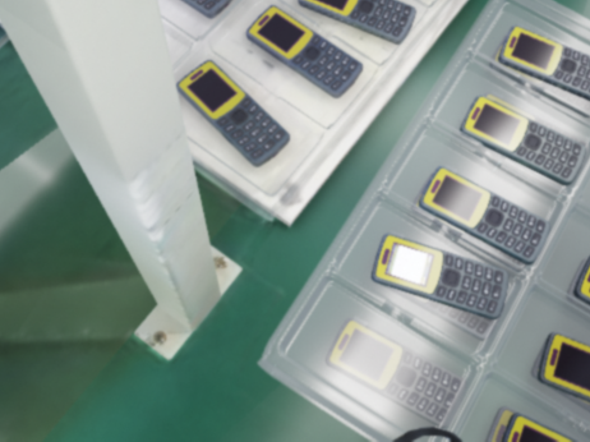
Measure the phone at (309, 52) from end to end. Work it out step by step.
Actual span ~ 12.3 cm
Opposite edges: (257, 17), (353, 83)
Span in pixels = sqrt((353 - 257)**2 + (83 - 17)**2) = 116 px
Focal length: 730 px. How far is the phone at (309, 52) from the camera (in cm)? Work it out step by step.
Depth = focal length * actual span / span in pixels = 730 * 12.3 / 116 = 77.4 cm
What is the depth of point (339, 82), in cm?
73.4
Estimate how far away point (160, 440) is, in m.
0.62
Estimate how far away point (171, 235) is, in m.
0.44
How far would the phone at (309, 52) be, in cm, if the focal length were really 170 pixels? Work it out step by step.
Depth = focal length * actual span / span in pixels = 170 * 12.3 / 116 = 18.0 cm
